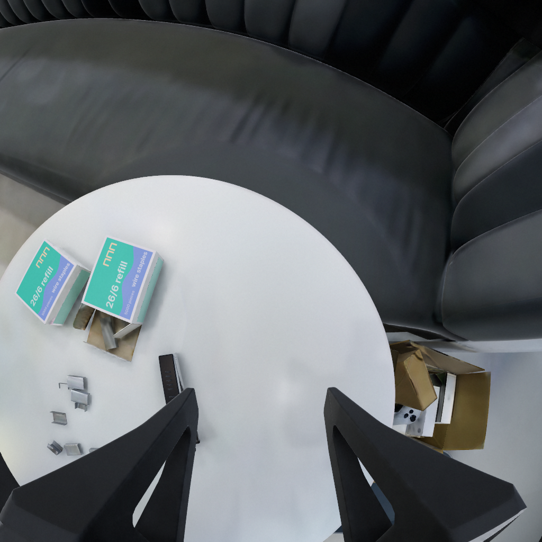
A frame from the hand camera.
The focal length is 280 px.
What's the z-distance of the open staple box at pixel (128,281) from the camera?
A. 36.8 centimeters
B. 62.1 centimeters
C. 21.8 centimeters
C.
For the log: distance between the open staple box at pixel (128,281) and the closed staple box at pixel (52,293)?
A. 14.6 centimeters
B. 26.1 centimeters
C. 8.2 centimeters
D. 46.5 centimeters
C.
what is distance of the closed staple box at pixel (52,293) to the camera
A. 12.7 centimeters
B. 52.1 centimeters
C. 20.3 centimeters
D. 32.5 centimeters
C.
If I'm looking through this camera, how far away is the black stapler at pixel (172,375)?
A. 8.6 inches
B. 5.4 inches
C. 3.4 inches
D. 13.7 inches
A.
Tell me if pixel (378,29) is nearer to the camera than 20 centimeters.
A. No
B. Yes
A.
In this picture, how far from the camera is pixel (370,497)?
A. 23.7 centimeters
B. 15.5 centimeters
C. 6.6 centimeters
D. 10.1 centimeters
C.
